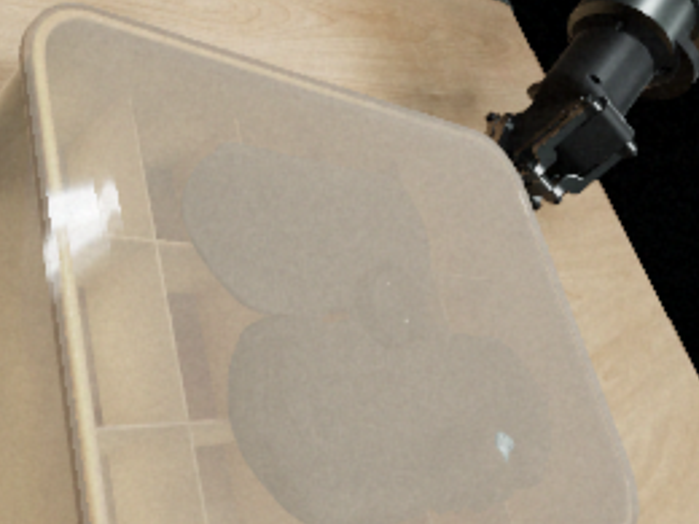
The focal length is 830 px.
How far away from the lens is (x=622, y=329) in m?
0.695

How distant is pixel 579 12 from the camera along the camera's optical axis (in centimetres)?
52.0

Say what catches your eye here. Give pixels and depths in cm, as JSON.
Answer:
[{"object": "translucent box lid", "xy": [278, 334], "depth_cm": 26.3}]

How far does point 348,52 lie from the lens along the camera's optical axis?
1.783ft

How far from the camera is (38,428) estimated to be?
221mm

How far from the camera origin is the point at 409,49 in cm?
61.4

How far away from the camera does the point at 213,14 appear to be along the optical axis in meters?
0.446

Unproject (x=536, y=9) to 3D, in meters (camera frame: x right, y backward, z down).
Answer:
(0.401, -1.910, -0.564)

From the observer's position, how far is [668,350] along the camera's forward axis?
748 millimetres

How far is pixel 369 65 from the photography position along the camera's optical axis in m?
0.558
